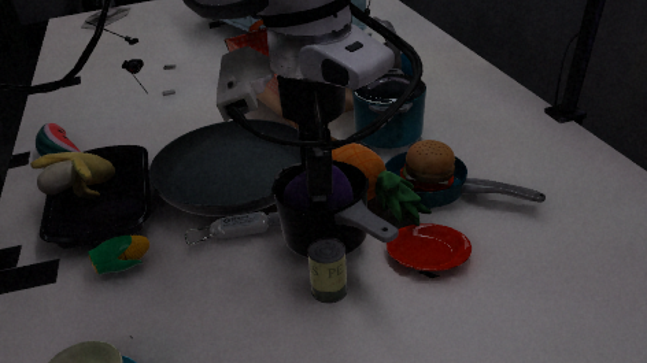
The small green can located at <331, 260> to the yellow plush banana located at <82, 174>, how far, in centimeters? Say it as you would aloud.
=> Forty-one centimetres.
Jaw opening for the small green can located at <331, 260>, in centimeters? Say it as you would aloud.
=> Four centimetres.
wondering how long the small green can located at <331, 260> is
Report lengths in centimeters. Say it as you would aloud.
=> Seven centimetres.
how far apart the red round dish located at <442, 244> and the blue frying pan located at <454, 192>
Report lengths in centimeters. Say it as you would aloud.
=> Nine centimetres.
